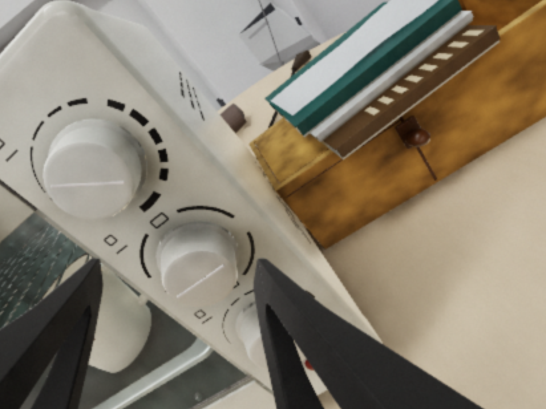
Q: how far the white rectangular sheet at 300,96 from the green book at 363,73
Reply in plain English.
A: My estimate is 2.2 inches.
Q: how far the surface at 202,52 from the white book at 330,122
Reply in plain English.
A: My estimate is 58.2 inches.
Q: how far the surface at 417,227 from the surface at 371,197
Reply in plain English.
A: My estimate is 1.6 inches.
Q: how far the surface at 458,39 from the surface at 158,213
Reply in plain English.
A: My estimate is 10.1 inches.
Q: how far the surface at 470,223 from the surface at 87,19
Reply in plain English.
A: My estimate is 11.4 inches.
